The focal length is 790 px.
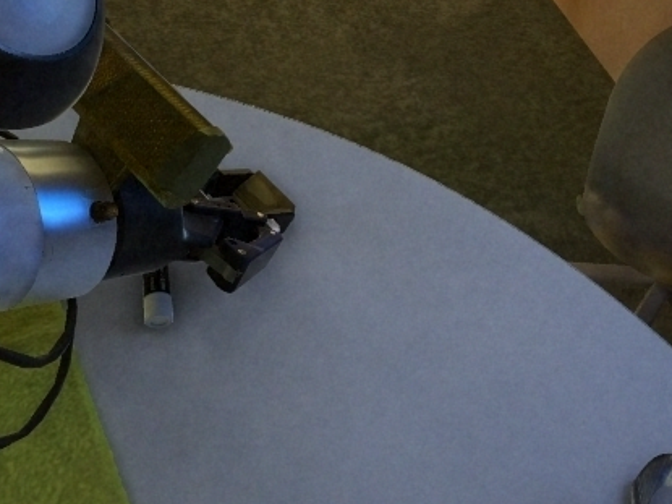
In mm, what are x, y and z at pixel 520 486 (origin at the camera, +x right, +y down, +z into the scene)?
(120, 152, 504)

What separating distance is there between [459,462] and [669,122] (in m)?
0.717

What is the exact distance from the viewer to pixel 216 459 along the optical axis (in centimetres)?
49.8

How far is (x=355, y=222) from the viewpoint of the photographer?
610 mm

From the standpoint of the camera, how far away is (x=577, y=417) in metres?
0.534

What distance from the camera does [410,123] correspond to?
5.456 ft

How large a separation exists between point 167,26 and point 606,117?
1.050 meters

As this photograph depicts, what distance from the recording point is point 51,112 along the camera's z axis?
1.063 feet

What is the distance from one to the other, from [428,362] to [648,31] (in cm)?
138.3

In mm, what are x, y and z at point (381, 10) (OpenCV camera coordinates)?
(109, -578, 1862)

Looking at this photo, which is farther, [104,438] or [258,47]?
[258,47]

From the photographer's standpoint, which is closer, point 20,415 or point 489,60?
point 20,415

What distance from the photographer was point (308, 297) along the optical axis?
1.866 ft

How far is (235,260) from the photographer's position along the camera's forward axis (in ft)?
1.610

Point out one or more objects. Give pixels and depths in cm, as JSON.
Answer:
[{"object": "black dry erase marker", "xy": [164, 310], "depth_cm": 53.3}]

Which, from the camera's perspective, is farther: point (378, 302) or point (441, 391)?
point (378, 302)

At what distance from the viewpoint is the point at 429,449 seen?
51.3cm

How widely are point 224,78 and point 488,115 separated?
57.5cm
